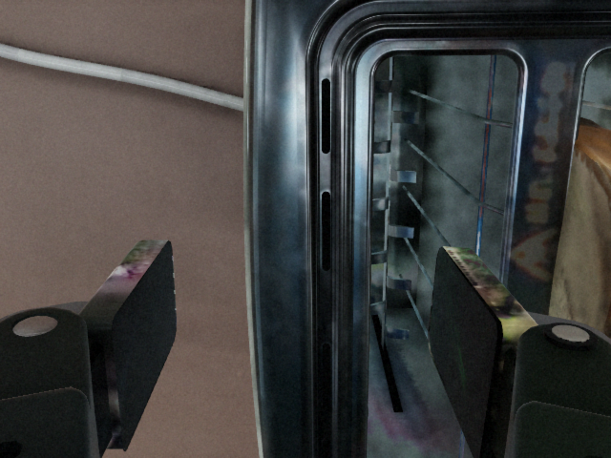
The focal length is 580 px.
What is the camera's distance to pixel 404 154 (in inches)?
11.82

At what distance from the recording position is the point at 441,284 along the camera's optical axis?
0.113 m

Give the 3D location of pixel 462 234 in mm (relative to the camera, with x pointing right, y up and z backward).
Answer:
(61, -2, -225)

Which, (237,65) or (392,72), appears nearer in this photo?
(392,72)

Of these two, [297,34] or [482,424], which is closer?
[482,424]

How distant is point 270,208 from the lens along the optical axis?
156 millimetres

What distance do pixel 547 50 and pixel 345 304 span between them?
0.084m

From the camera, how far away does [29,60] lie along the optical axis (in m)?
0.311

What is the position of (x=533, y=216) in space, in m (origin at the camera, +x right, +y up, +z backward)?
(0.061, 0.003, -0.156)

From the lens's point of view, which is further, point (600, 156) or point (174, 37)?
point (174, 37)

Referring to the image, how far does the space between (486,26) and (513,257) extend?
2.41 inches

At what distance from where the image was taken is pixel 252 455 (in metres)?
0.395

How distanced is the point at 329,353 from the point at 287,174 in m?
0.055

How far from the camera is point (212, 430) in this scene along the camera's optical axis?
38.9 cm

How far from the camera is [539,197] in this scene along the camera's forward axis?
15.4cm

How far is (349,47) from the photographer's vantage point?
0.142 metres

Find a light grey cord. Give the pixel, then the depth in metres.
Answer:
(48, 59), 0.311 metres

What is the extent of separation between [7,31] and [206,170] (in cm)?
12.9
